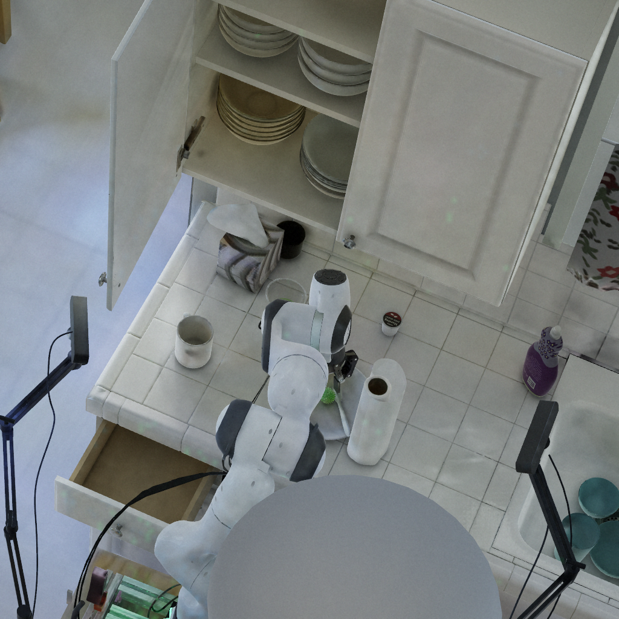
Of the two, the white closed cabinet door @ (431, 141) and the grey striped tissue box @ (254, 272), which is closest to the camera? The white closed cabinet door
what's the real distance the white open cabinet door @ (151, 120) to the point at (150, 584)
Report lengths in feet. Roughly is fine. 4 feet
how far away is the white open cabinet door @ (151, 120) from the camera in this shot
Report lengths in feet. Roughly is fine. 11 feet
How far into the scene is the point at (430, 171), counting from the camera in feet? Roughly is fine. 12 feet
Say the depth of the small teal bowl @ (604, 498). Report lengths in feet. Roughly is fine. 14 feet
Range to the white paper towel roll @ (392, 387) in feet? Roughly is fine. 13 feet
